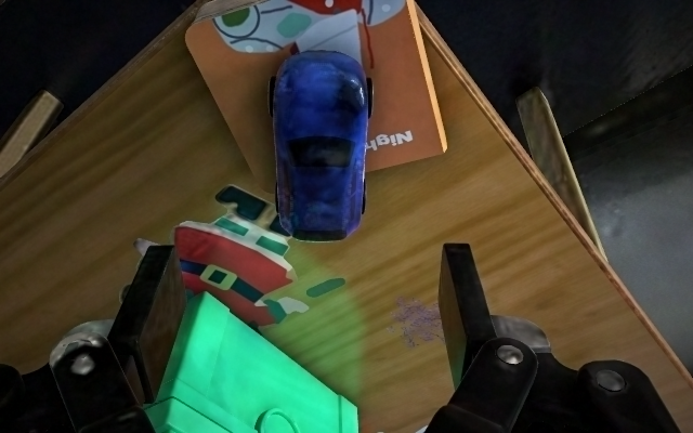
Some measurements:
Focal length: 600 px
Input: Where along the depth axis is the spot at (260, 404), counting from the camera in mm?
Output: 292 mm
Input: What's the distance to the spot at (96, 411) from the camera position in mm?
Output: 111 mm
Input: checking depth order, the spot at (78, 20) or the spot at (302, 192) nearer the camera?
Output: The spot at (302, 192)
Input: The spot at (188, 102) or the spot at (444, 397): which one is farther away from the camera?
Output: The spot at (444, 397)
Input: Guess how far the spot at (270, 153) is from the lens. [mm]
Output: 219 mm
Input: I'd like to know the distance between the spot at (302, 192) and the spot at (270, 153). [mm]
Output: 28 mm
